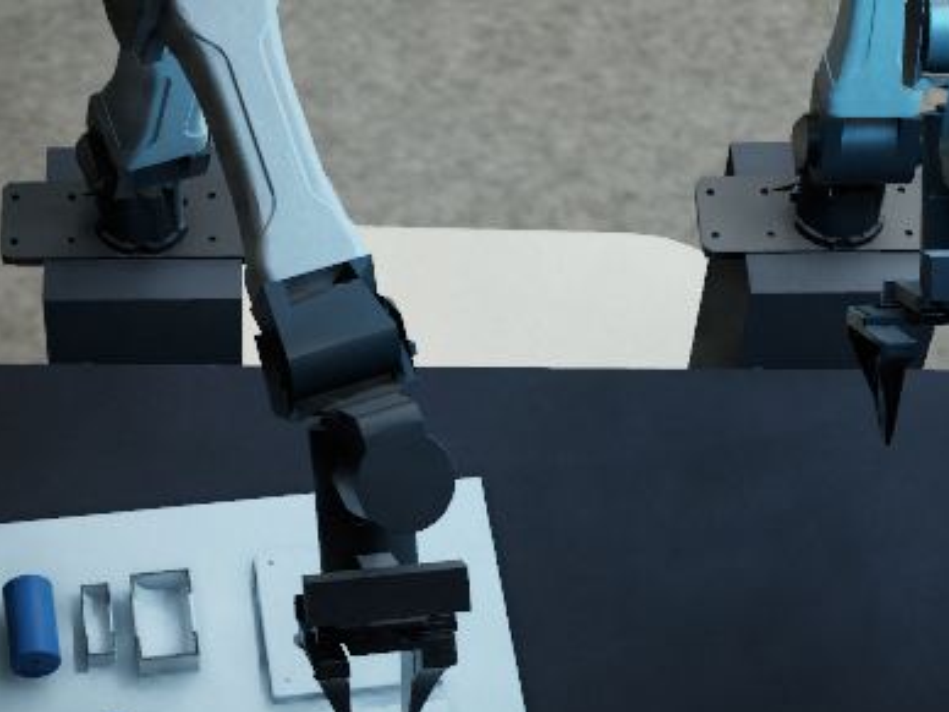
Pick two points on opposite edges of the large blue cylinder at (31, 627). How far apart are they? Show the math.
Physical span ≈ 6.6 cm
Edge pixels: (25, 575), (37, 677)
Span in pixels = √((37 − 25)² + (677 − 575)²) = 103 px
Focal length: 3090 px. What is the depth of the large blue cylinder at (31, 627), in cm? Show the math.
Depth = focal length × physical span / span in pixels = 3090 × 6.6 / 103 = 198.0 cm
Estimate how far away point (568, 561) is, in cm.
205.3
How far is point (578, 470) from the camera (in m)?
2.096
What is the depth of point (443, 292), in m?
2.888
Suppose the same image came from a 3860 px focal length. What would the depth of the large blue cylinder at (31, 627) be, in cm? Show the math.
Depth = focal length × physical span / span in pixels = 3860 × 6.6 / 103 = 247.3 cm
